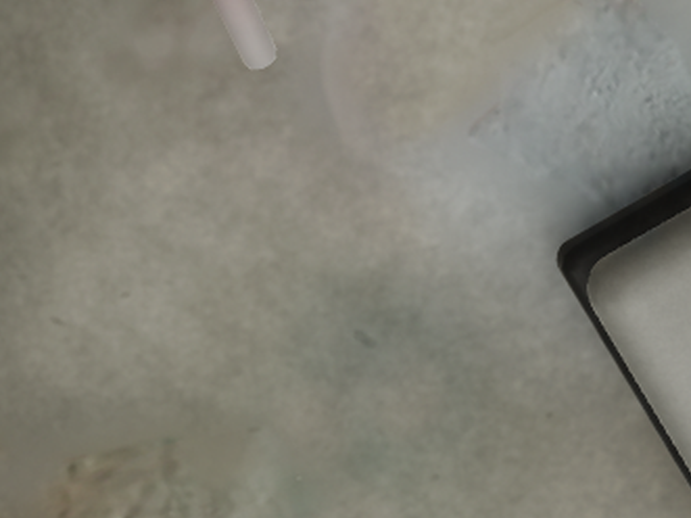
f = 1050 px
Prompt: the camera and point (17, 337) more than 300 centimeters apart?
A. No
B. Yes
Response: A. No

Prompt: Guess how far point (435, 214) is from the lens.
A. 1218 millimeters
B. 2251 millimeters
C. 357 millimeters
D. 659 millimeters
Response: A. 1218 millimeters

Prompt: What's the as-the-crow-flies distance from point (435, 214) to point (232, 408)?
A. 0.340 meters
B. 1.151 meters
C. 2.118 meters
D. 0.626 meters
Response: A. 0.340 meters

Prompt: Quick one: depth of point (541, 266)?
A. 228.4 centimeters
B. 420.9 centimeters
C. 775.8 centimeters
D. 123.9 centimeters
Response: D. 123.9 centimeters

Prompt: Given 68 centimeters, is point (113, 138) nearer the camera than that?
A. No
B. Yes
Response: A. No

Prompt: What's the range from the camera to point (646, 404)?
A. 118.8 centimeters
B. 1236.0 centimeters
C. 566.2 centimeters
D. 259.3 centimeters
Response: A. 118.8 centimeters

